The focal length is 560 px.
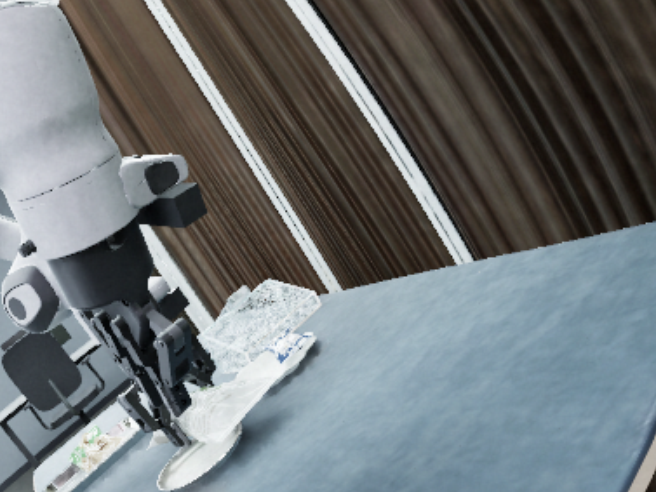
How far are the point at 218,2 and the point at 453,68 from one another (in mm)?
460

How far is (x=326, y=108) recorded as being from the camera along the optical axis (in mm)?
899

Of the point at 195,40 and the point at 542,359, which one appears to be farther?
the point at 195,40

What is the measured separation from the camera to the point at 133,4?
120.2 centimetres

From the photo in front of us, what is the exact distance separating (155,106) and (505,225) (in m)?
0.901

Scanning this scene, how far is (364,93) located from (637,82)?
385mm

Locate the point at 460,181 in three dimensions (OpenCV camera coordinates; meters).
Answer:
(0.191, -0.095, 0.795)

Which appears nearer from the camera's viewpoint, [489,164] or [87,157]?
[87,157]

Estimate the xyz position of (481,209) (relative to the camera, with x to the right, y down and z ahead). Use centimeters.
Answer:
(22.3, -5.5, 79.7)

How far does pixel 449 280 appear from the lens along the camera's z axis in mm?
724

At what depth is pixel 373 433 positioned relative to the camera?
0.480 metres

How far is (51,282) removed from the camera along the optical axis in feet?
2.006

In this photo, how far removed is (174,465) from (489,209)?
56.4cm

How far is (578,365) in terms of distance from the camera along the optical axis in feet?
1.265

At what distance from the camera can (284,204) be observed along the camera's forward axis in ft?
4.092

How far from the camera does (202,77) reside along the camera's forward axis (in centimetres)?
120.9

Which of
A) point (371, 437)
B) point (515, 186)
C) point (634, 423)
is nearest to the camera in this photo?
point (634, 423)

